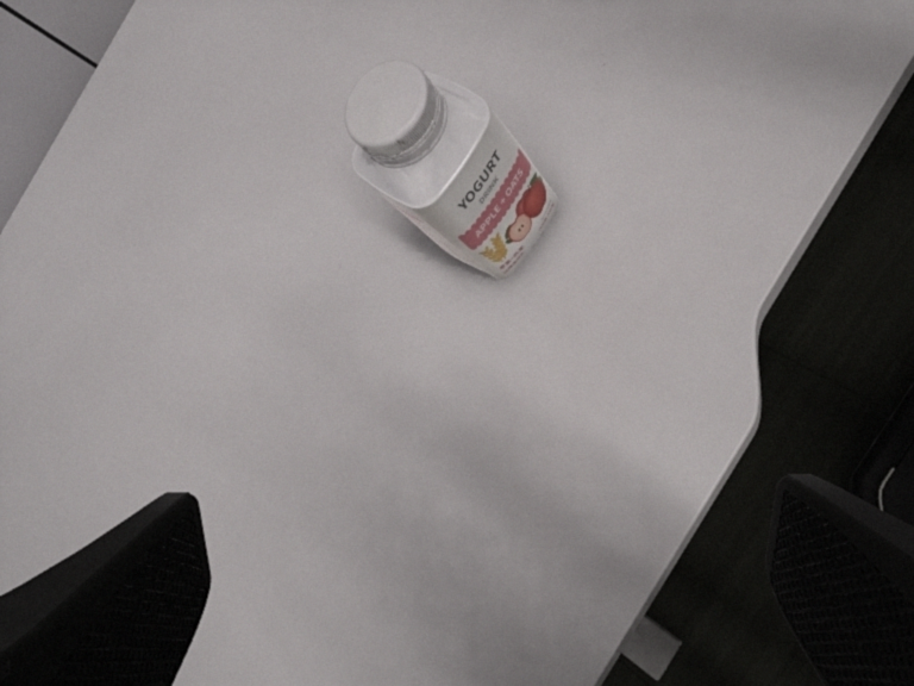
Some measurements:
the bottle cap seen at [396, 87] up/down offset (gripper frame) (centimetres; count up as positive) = +8
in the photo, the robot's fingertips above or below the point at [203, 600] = above
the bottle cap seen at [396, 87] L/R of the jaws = left
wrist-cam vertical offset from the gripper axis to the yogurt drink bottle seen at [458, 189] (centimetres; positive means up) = +3
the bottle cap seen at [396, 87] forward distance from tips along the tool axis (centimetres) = 19
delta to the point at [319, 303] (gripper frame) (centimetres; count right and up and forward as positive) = (-9, -5, +30)
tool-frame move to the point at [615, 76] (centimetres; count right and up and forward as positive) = (+8, +8, +30)
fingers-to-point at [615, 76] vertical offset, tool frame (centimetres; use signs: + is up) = +8
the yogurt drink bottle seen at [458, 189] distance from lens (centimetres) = 30
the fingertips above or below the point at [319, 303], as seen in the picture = below
